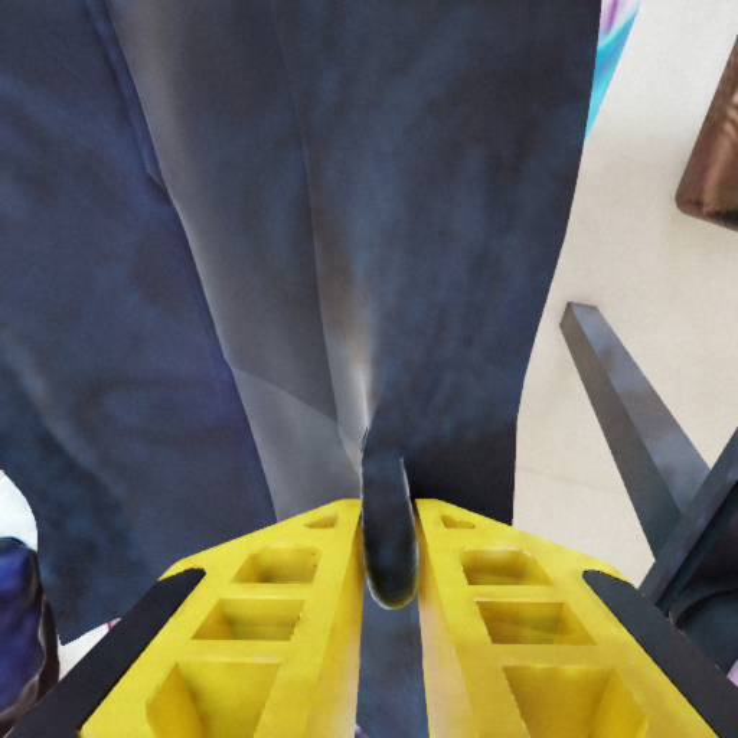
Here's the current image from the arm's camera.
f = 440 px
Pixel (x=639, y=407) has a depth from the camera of 40 centimeters.
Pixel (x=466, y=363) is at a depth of 9 centimeters.
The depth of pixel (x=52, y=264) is 25 centimeters.
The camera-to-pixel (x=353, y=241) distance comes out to 12 centimeters.
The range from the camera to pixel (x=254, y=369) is 22 centimeters.
